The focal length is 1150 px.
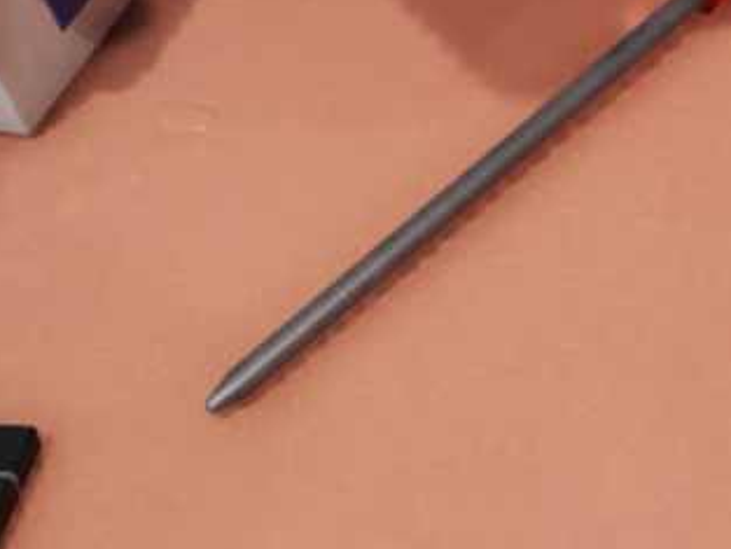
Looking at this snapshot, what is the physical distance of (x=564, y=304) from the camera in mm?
175

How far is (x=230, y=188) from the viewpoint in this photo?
0.687ft

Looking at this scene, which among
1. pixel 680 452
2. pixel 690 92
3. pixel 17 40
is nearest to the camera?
pixel 680 452

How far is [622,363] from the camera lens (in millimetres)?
166

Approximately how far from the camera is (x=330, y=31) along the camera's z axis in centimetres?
23.4

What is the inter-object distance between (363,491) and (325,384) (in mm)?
20

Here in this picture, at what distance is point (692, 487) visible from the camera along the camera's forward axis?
0.498 feet

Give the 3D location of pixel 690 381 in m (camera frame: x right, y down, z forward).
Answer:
(0.046, 0.015, 0.162)

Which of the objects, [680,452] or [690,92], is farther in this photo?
[690,92]

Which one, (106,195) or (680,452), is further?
(106,195)

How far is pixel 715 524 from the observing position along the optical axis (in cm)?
14.8

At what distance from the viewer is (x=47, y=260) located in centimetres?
20.7

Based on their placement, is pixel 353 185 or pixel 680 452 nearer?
pixel 680 452

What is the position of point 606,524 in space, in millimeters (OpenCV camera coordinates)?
(31, 32, 151)

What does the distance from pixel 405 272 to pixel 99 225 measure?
0.199 ft

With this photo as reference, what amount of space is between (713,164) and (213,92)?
0.099 metres

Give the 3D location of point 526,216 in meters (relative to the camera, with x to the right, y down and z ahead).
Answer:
(0.027, -0.010, 0.189)

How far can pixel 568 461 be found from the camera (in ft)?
0.519

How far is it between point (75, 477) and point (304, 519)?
0.037 m

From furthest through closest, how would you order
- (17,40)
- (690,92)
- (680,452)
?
(17,40), (690,92), (680,452)

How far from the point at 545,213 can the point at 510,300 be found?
1.9cm

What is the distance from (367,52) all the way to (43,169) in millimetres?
68

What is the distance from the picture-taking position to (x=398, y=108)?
21.4 cm
